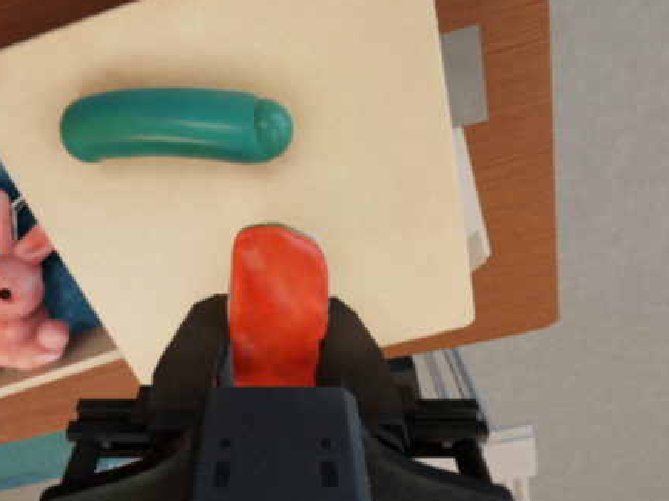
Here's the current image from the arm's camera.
- Find the depth of the pink plush toy at 10,293. Round it.
- about 21 centimetres
- Find the depth of point 520,205. Round it.
- about 31 centimetres
- Find the depth of the green cucumber toy at 219,128. Round it.
- about 14 centimetres
- Find the depth of point 100,137. Round it.
- about 14 centimetres
- Find the depth of point 338,463. Round it.
- about 8 centimetres
- Find the depth of point 82,2. Round it.
- about 23 centimetres
- What distance separates point 100,137 from the pink plush toy at 10,293? Round it.
- about 11 centimetres
